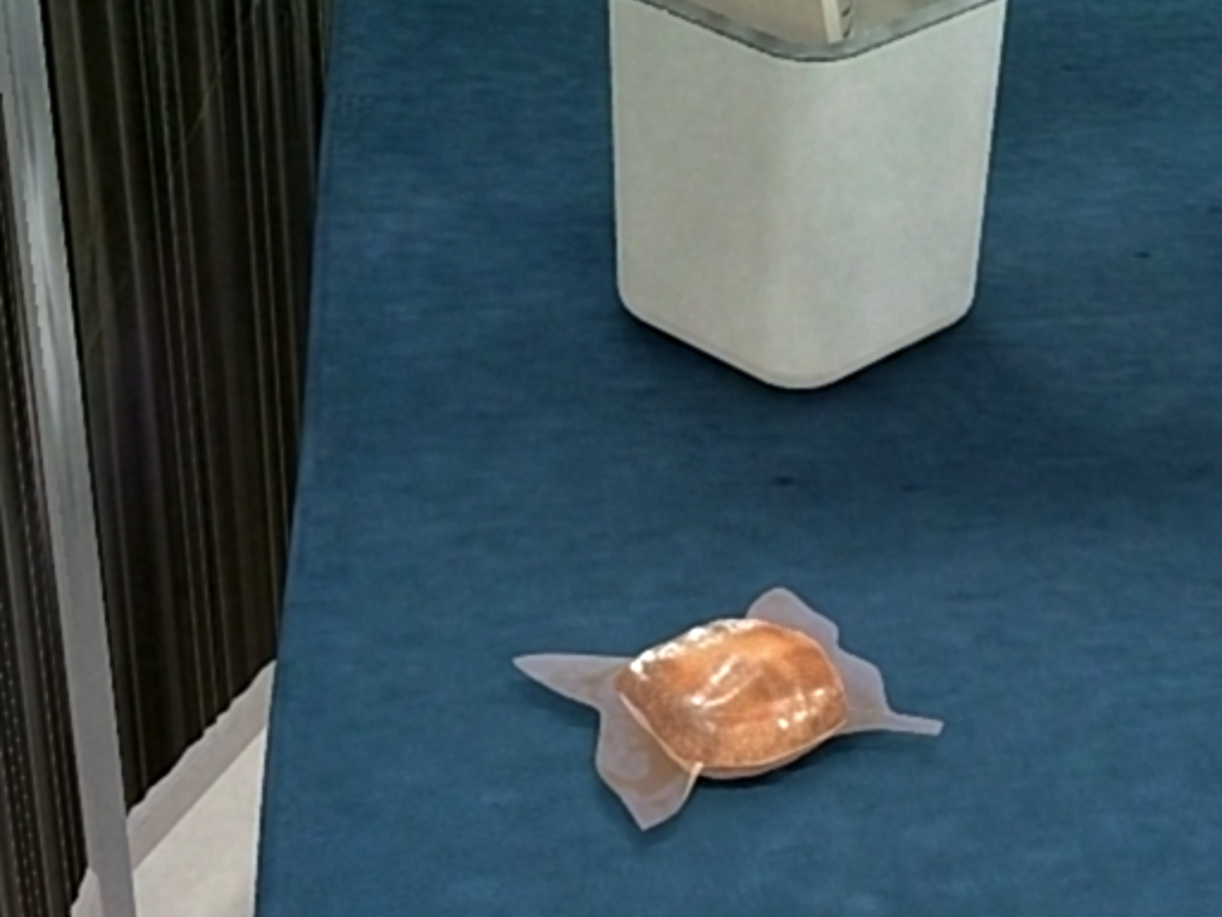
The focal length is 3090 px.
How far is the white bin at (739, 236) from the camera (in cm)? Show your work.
True size ≈ 16.7 cm
Edge pixels: (612, 87), (995, 98)
Size in pixels = sqrt((995 - 612)^2 + (98 - 87)^2) = 383 px
Distance = focal length * true size / size in pixels = 3090 * 16.7 / 383 = 134.7 cm
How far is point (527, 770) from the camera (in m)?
1.120
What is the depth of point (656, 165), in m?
1.349
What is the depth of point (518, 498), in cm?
127.9
